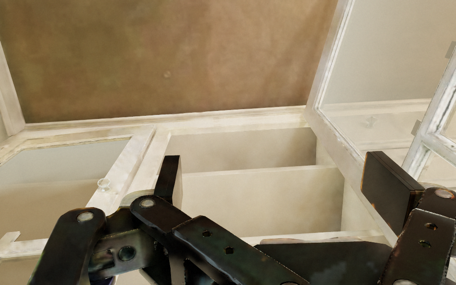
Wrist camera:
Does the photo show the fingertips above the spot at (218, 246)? Yes.
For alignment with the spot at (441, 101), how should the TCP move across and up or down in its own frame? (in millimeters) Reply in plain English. It's 312mm to the right and 61mm down.
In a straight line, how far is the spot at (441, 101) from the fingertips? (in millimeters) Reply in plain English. My estimate: 448mm.
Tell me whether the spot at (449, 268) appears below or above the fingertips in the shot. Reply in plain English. The spot at (449, 268) appears below the fingertips in the shot.
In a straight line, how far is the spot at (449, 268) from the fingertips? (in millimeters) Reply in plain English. My estimate: 399mm.
